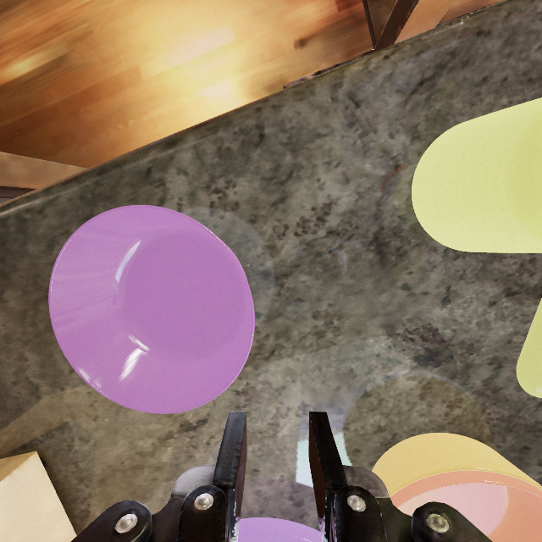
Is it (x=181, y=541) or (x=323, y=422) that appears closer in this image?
(x=181, y=541)

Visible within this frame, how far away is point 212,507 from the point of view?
8.2 cm

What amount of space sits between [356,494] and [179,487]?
0.167 feet

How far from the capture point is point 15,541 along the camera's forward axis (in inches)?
8.90

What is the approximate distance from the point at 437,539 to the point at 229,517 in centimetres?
5.5

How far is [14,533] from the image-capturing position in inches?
8.93

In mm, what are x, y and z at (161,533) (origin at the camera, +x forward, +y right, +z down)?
(81, -28, 67)

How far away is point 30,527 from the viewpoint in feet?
0.780

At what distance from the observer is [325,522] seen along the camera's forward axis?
0.093m

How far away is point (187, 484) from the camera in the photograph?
95 mm

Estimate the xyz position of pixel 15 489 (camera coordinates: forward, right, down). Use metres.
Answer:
(0.236, -0.189, 0.162)

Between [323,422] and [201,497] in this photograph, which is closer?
[201,497]

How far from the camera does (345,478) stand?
9.5 centimetres

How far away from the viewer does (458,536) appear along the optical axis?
0.075m

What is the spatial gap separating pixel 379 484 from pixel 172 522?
0.060m

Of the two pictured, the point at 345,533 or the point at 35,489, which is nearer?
the point at 345,533

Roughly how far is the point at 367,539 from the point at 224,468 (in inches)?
1.74
